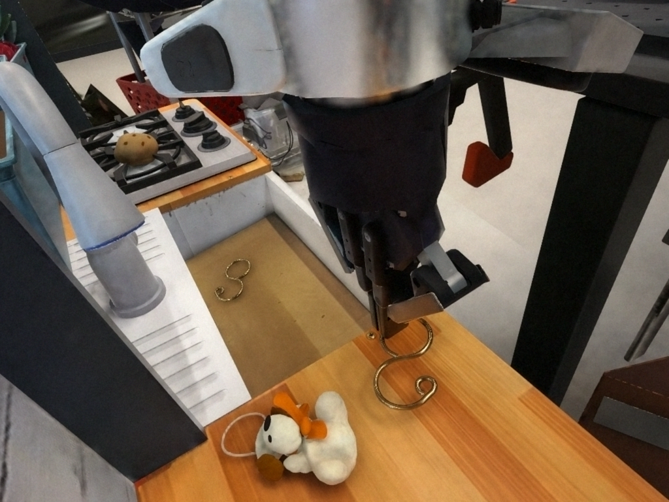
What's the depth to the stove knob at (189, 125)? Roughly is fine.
25 inches
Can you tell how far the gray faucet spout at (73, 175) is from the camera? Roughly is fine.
9 inches
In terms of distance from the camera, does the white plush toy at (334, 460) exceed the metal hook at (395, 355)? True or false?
false
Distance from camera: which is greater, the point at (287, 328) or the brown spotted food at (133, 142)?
the brown spotted food at (133, 142)
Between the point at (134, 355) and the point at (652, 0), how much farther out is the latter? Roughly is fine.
5 inches
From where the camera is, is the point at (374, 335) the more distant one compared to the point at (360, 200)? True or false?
true
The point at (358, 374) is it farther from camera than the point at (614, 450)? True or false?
false
